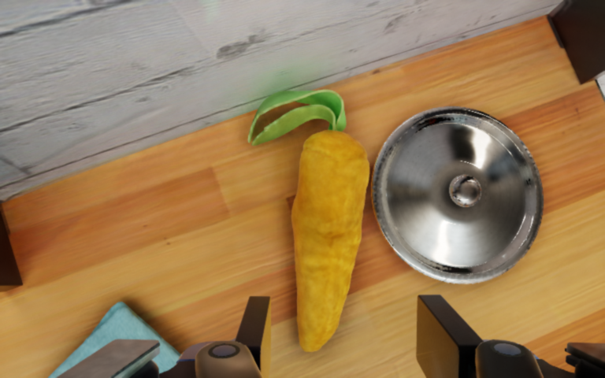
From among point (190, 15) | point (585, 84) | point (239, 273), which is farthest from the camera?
point (585, 84)

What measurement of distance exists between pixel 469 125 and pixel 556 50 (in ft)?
0.252

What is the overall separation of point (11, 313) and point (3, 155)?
0.082 metres

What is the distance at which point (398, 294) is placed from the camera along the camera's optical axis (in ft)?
0.788

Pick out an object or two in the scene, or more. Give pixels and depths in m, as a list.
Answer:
- metal pot lid (476, 207): 0.248 m
- yellow carrot toy (333, 248): 0.211 m

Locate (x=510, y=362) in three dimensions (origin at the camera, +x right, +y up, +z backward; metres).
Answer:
(0.042, -0.035, -0.091)

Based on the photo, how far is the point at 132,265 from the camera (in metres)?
0.227

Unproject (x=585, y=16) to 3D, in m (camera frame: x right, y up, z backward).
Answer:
(0.158, 0.096, -0.252)

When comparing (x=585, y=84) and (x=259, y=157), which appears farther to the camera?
(x=585, y=84)

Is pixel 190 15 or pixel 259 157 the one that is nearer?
pixel 190 15

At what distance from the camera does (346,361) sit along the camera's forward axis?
232 mm

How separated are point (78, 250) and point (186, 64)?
4.56 inches

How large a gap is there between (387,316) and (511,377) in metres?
0.156

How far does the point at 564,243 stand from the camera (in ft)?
0.837

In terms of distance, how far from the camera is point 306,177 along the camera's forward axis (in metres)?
0.206

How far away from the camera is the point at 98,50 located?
0.472 ft

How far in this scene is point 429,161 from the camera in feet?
0.819

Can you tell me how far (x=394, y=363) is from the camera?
23.5cm
